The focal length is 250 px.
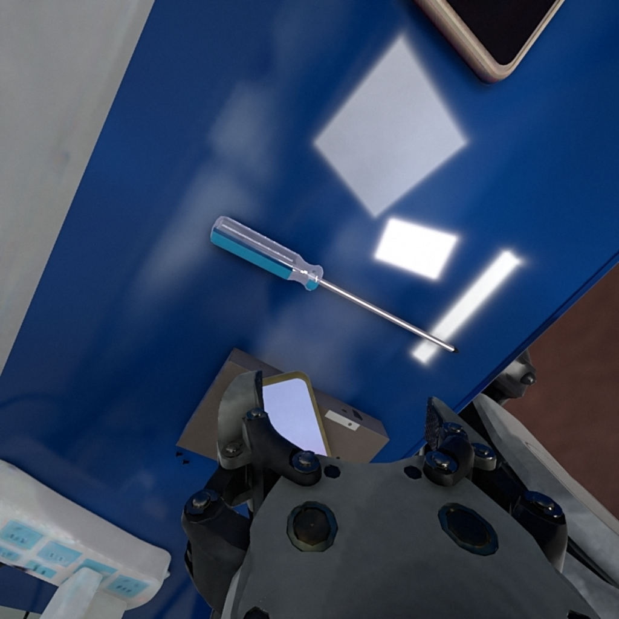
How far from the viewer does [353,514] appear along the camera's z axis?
66mm

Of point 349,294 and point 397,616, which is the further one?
point 349,294

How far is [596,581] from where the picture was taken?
20.6cm

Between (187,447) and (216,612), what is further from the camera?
(187,447)

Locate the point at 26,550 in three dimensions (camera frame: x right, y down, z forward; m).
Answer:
(-0.288, 0.245, 0.255)

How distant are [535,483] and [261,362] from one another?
0.352m

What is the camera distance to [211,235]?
18.1 cm

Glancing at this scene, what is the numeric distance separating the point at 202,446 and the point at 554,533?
245mm

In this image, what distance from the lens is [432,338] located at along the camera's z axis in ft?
0.754

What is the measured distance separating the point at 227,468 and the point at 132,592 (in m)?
0.373

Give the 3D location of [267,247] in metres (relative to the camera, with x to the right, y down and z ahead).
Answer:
(-0.031, -0.046, 0.186)

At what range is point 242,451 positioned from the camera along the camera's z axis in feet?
0.327

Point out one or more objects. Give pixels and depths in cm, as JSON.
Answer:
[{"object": "flat rectangular box", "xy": [330, 407], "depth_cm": 23.7}, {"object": "white charger", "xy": [74, 604], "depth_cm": 24.6}]

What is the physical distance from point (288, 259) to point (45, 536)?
0.370 metres

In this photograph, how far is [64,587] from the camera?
26.0cm

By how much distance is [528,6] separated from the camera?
156 mm

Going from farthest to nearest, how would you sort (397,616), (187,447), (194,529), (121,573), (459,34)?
1. (121,573)
2. (187,447)
3. (459,34)
4. (194,529)
5. (397,616)

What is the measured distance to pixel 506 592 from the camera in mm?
50
